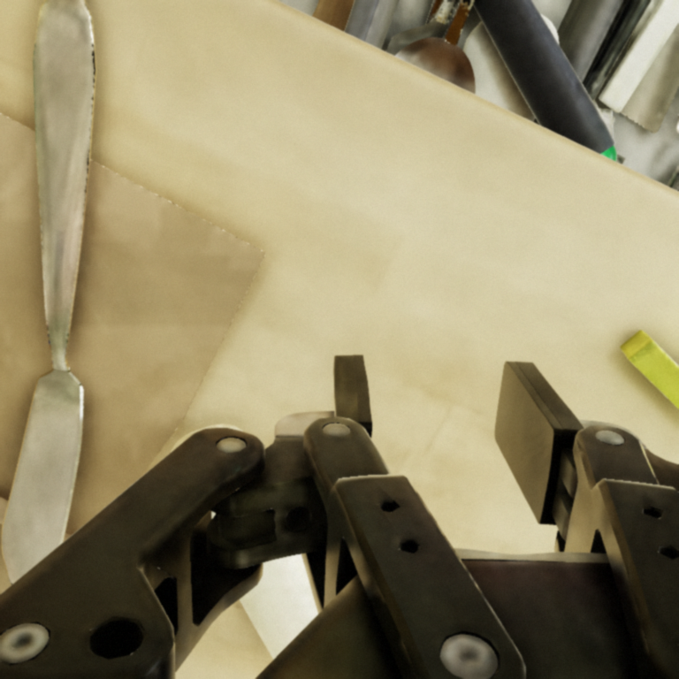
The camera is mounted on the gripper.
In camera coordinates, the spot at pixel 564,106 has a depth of 0.341 meters.
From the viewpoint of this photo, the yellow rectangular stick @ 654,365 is 0.224 meters away.
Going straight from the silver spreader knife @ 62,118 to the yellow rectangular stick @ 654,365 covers 0.195 meters.
